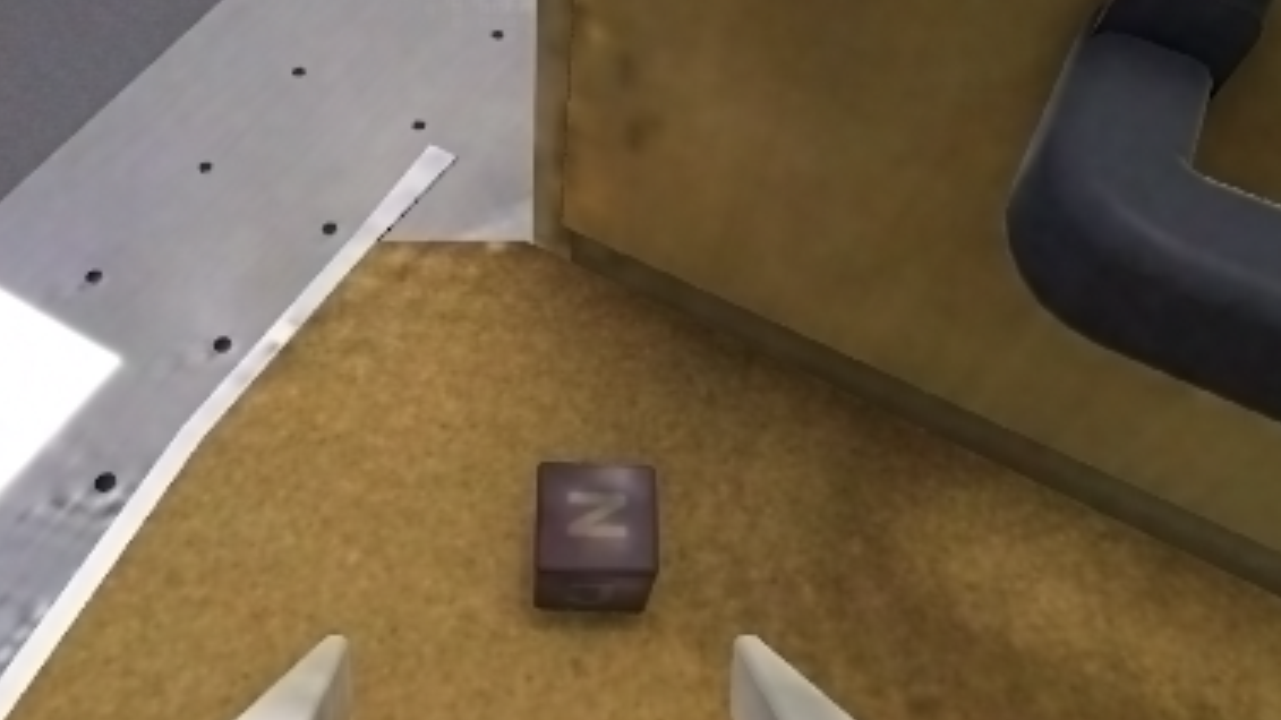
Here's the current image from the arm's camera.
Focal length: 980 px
### With the gripper opened to 60 millimetres, will the purple block at pixel (609, 534) fit between the fingers?
Yes

